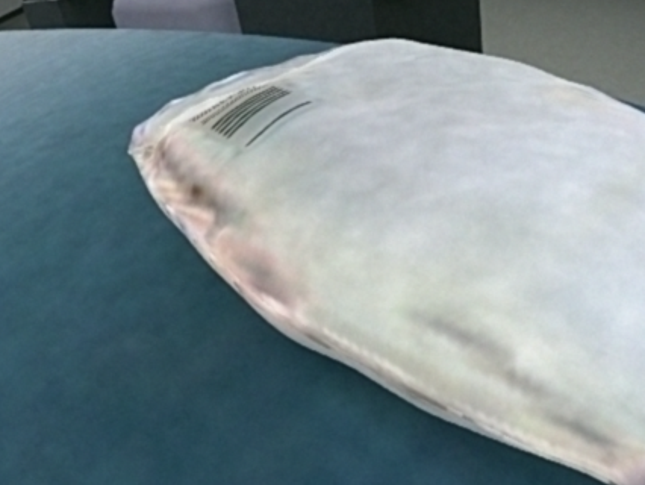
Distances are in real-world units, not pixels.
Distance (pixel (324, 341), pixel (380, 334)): 0.014 metres
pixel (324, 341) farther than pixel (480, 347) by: 0.020 metres
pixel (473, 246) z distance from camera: 0.093 metres
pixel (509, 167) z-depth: 0.105 metres
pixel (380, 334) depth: 0.092 metres
